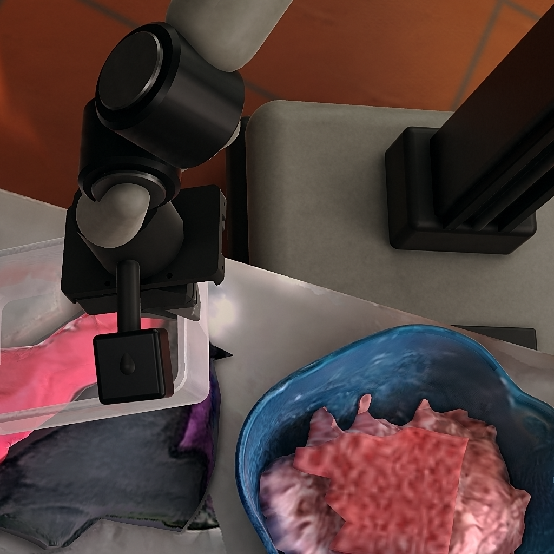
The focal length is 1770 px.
Verify: point column 549, row 159 has smaller depth from the camera than the red meat located at column 386, row 475. Yes or no?
no
i need the depth for point column 470, row 66
(in m) Number only.
2.42
Distance between point column 13, row 31 and the red meat located at column 386, row 475 please
(in m) Number only.
1.13
Compute the norm of the vector from point column 526, row 357 to point column 470, row 66. (in m) Number only.
1.01
Compare the depth of point column 526, row 357 and point column 13, row 31; which is closer to the camera?
point column 526, row 357
How far does the camera sit from point column 355, row 306 (m)? Number only.
1.45
